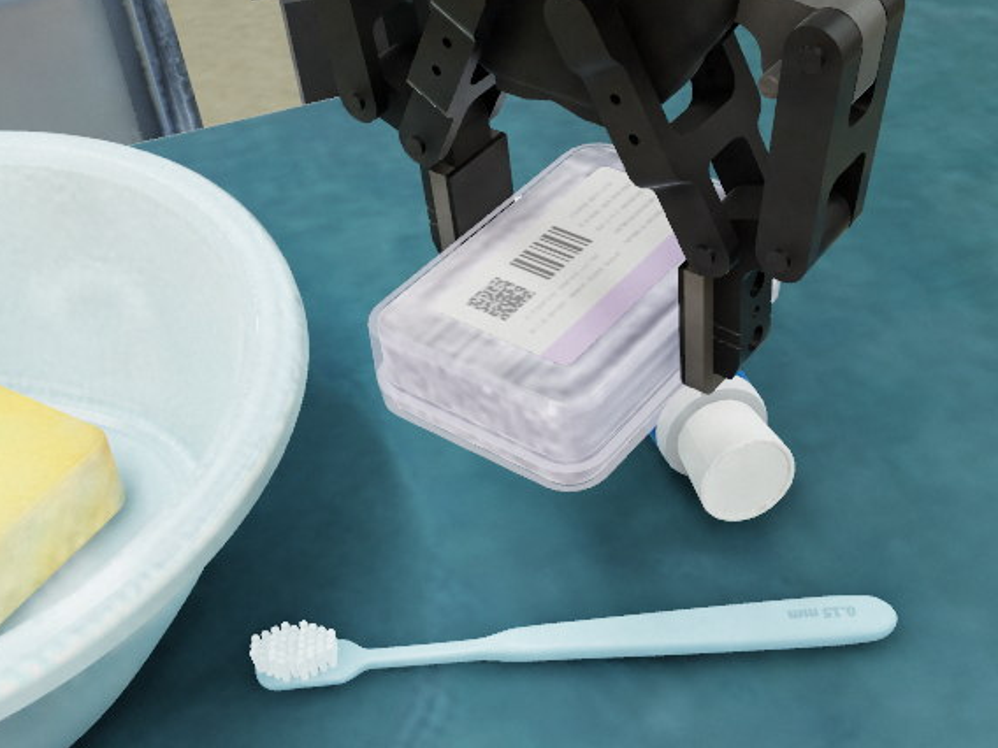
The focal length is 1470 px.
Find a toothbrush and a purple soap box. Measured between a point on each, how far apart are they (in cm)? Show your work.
Toothbrush: pixel (310, 647), depth ≈ 42.3 cm
Purple soap box: pixel (556, 395), depth ≈ 31.6 cm
Difference across the image ≈ 10.0 cm
Depth difference = 42.3 - 31.6 = 10.7 cm
Total distance = √(difference across the image² + depth difference²) = √(10.0² + 10.7²) = 14.6 cm
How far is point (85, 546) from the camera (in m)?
0.468
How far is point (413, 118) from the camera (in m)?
0.342
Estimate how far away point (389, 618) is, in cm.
44.7
